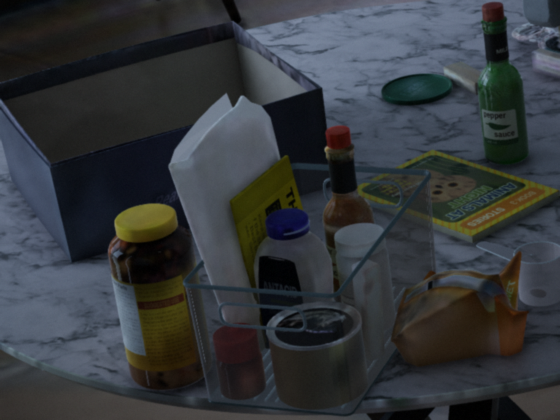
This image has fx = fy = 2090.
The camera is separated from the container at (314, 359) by 1.8m.
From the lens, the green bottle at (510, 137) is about 2.2m away.
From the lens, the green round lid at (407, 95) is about 2.5m away.
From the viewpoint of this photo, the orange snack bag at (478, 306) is 1.9m away.
